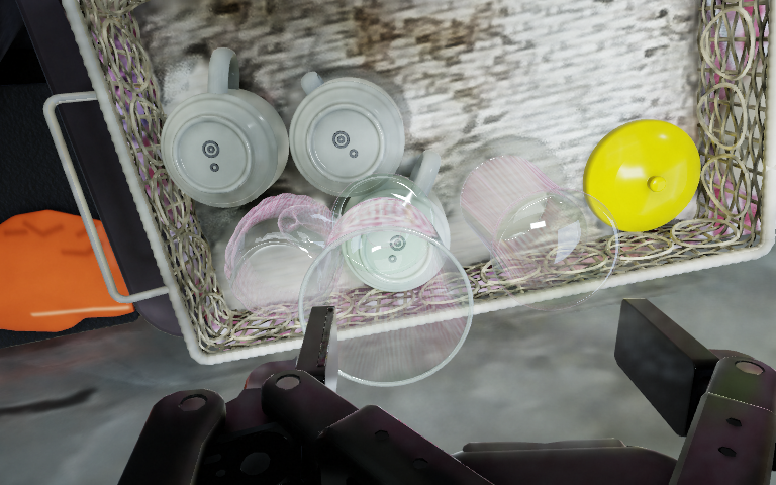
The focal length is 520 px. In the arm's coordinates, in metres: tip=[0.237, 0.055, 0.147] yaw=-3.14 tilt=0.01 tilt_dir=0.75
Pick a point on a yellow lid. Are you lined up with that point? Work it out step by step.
Yellow lid: at (624, 163)
Spot straight below the gripper: (450, 260)
Error right in the image ≈ 0.153 m
Error up in the image ≈ 0.007 m
Image right, in the arm's axes = (cos(yaw), sin(yaw)) = (cos(-3.14), sin(-3.14)) = (-1.000, -0.002)
Image up, in the arm's axes = (-sin(yaw), cos(yaw)) = (0.002, -1.000)
Move = error right · image right + error up · image up = 0.153 · (-1.000, -0.002) + 0.007 · (0.002, -1.000) = (-0.153, -0.007) m
Target = tip + move = (0.237, 0.055) + (-0.153, -0.007) = (0.084, 0.048) m
Length of the move = √((-0.153)² + (-0.007)²) = 0.153 m
Lined up (within 0.02 m)? 0.153 ≥ 0.02, so no
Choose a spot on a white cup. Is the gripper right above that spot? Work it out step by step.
White cup: at (337, 149)
Spot straight below the gripper: (450, 260)
Error right in the image ≈ -0.055 m
Error up in the image ≈ 0.026 m
Image right, in the arm's axes = (cos(yaw), sin(yaw)) = (cos(-3.14), sin(-3.14)) = (-1.000, -0.002)
Image up, in the arm's axes = (-sin(yaw), cos(yaw)) = (0.002, -1.000)
Move = error right · image right + error up · image up = -0.055 · (-1.000, -0.002) + 0.026 · (0.002, -1.000) = (0.055, -0.026) m
Target = tip + move = (0.237, 0.055) + (0.055, -0.026) = (0.292, 0.029) m
Length of the move = √(0.055² + (-0.026)²) = 0.061 m
Lined up (within 0.02 m)? 0.061 ≥ 0.02, so no
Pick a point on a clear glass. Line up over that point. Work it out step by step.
Clear glass: at (407, 293)
Spot straight below the gripper: (450, 260)
Error right in the image ≈ -0.013 m
Error up in the image ≈ -0.048 m
Image right, in the arm's axes = (cos(yaw), sin(yaw)) = (cos(-3.14), sin(-3.14)) = (-1.000, -0.002)
Image up, in the arm's axes = (-sin(yaw), cos(yaw)) = (0.002, -1.000)
Move = error right · image right + error up · image up = -0.013 · (-1.000, -0.002) + (-0.048) · (0.002, -1.000) = (0.013, 0.048) m
Target = tip + move = (0.237, 0.055) + (0.013, 0.048) = (0.250, 0.103) m
Length of the move = √(0.013² + 0.048²) = 0.050 m
Lined up to begin with (within 0.02 m)? 0.050 ≥ 0.02, so no
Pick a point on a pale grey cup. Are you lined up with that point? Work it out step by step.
Pale grey cup: at (233, 151)
Spot straight below the gripper: (450, 260)
Error right in the image ≈ -0.122 m
Error up in the image ≈ 0.026 m
Image right, in the arm's axes = (cos(yaw), sin(yaw)) = (cos(-3.14), sin(-3.14)) = (-1.000, -0.002)
Image up, in the arm's axes = (-sin(yaw), cos(yaw)) = (0.002, -1.000)
Move = error right · image right + error up · image up = -0.122 · (-1.000, -0.002) + 0.026 · (0.002, -1.000) = (0.122, -0.026) m
Target = tip + move = (0.237, 0.055) + (0.122, -0.026) = (0.359, 0.029) m
Length of the move = √(0.122² + (-0.026)²) = 0.125 m
Lined up (within 0.02 m)? 0.125 ≥ 0.02, so no
